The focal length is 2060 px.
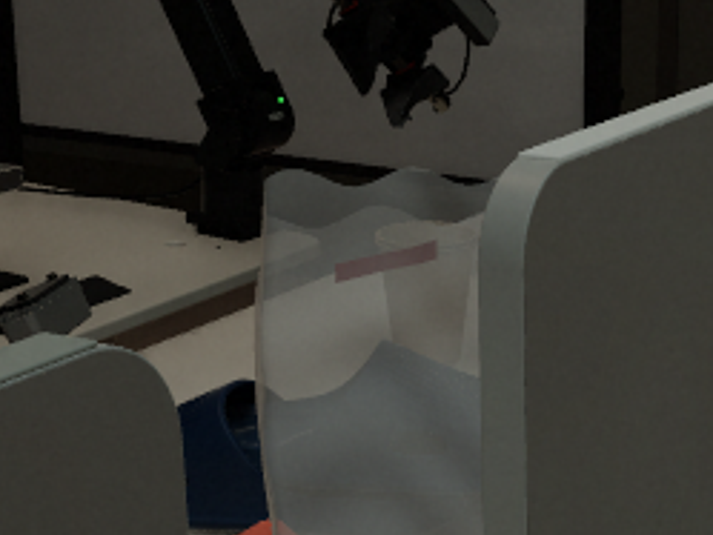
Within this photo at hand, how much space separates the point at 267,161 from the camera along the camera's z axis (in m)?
2.826

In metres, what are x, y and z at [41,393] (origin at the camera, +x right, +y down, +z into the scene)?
(-0.074, 0.030, 0.501)

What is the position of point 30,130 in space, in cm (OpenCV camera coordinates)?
(-46.1, -19.4, 303.9)

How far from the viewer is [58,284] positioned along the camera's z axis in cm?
114.3

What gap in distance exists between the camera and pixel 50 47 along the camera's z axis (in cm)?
298.8

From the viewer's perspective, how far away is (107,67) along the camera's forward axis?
2.941m

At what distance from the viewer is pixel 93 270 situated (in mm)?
1947

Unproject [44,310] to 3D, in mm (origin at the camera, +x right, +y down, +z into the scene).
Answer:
(-163, 23, 1116)

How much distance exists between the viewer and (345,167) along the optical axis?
2.760 metres

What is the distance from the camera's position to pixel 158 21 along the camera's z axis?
9.432 ft

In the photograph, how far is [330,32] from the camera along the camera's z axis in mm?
1831

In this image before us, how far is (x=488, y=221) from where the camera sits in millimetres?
725
